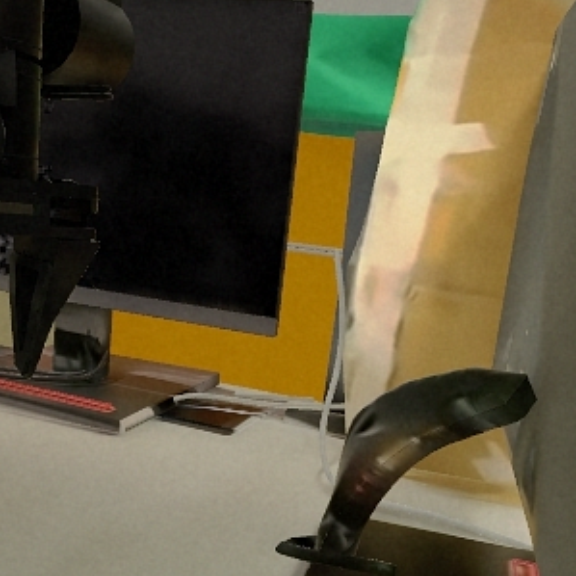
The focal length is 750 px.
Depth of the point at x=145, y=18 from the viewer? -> It's roughly 697 millimetres from the lens.
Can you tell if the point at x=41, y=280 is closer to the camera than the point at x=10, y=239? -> Yes
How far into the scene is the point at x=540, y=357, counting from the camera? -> The camera is 413 millimetres from the point at x=540, y=357.
